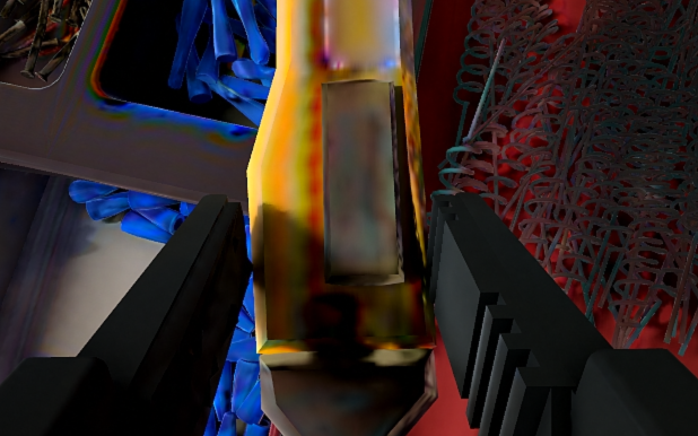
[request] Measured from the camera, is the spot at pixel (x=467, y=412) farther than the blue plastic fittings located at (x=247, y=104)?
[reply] No.
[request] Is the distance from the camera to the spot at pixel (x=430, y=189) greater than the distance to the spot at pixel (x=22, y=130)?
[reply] Yes.
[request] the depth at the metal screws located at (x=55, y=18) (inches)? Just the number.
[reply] 6.8
